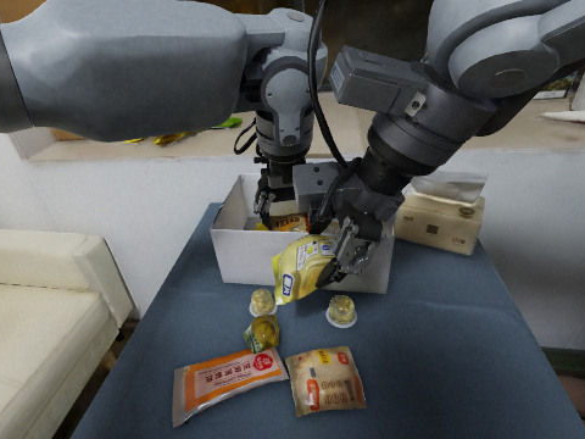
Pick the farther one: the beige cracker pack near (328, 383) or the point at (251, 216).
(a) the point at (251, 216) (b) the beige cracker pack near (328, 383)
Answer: a
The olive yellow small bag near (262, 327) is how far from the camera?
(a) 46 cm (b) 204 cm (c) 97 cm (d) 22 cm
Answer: a
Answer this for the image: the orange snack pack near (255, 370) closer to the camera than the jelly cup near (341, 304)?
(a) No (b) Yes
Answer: b
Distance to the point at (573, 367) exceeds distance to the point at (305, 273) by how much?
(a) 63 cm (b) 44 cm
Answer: a
